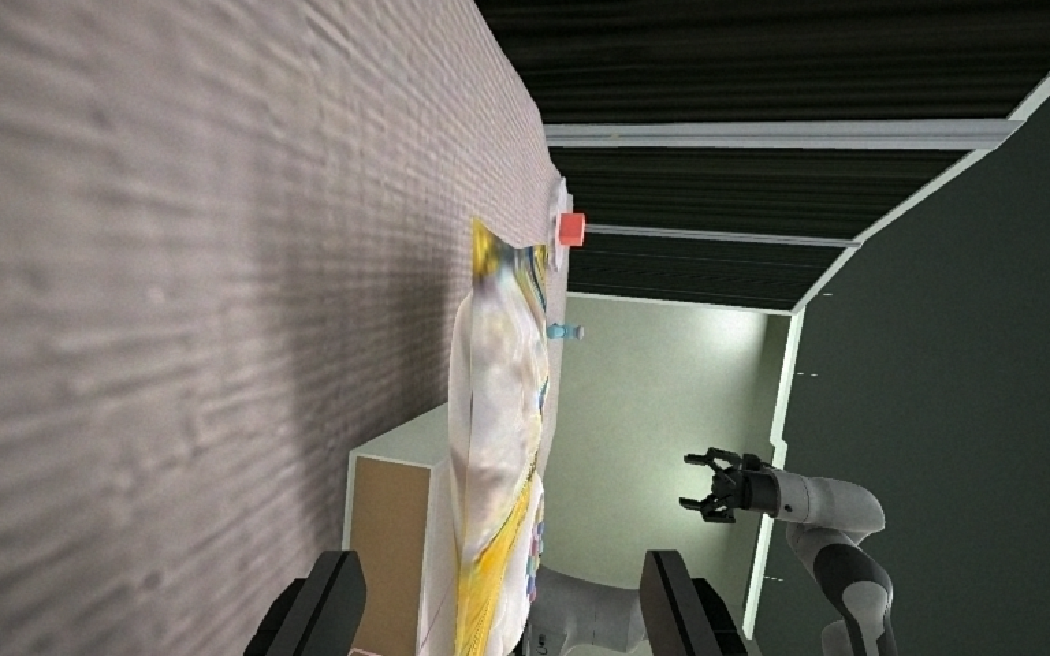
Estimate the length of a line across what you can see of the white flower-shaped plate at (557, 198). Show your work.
True span ≈ 17.5 cm
Edge pixels: (554, 271), (559, 178)
Apparent span = sqrt((559 - 554)^2 + (271 - 178)^2) = 93 px
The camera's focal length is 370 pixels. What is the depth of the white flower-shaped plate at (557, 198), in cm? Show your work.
Distance = focal length * true span / apparent span = 370 * 17.5 / 93 = 69.6 cm
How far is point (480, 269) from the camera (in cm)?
12.1
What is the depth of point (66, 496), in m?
0.074
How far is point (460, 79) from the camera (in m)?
0.240
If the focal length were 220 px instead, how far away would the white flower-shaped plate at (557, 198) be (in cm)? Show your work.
Distance = focal length * true span / apparent span = 220 * 17.5 / 93 = 41.4 cm
